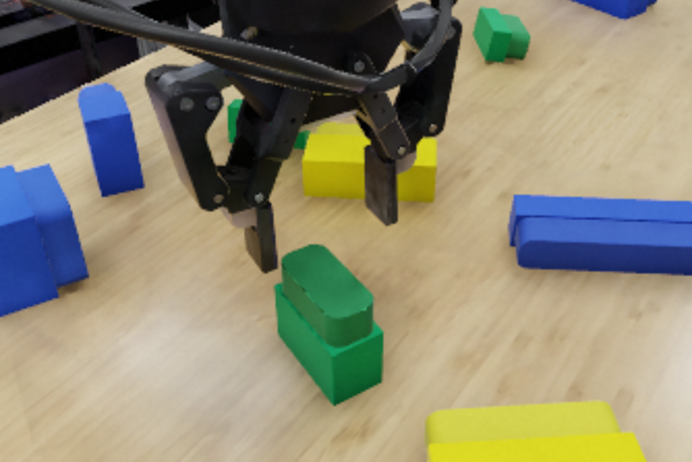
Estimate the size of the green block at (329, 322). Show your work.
Physical span: about 8.4 cm
Opposite edges: (281, 259), (377, 383)
Span in pixels = sqrt((377 - 281)^2 + (383 - 259)^2) = 157 px
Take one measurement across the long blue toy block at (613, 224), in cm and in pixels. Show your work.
Physical span: about 4.7 cm
Opposite edges: (612, 271), (614, 199)
Span in pixels = sqrt((614 - 612)^2 + (271 - 199)^2) = 72 px
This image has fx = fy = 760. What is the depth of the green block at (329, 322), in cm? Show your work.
Distance from the camera = focal length * physical span / span in pixels = 760 * 8.4 / 157 = 40.7 cm
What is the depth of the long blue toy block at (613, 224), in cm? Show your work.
Distance from the camera = focal length * physical span / span in pixels = 760 * 4.7 / 72 = 49.6 cm
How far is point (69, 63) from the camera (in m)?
2.147
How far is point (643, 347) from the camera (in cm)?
43.8
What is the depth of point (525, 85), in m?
0.708
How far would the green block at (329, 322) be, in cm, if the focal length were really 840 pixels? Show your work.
Distance from the camera = focal length * physical span / span in pixels = 840 * 8.4 / 157 = 44.9 cm
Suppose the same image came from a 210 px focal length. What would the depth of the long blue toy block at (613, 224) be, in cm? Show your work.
Distance from the camera = focal length * physical span / span in pixels = 210 * 4.7 / 72 = 13.7 cm
